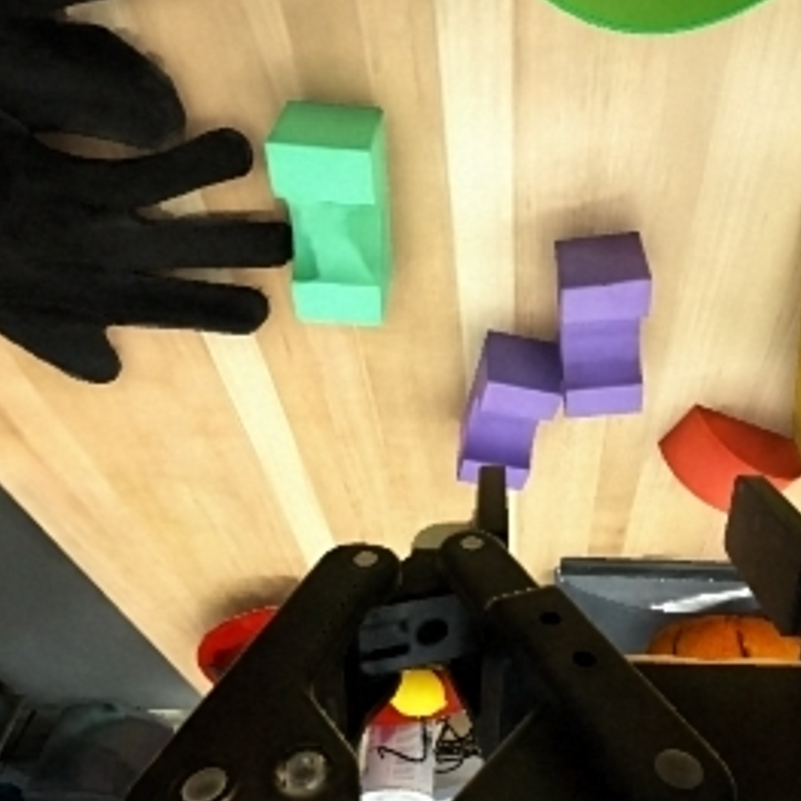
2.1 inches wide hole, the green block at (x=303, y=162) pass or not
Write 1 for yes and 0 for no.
1
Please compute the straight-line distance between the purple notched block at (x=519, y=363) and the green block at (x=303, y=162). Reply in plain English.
About 5.2 inches apart.
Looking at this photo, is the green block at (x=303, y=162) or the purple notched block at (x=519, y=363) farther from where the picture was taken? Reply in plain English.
The purple notched block, I'd say.
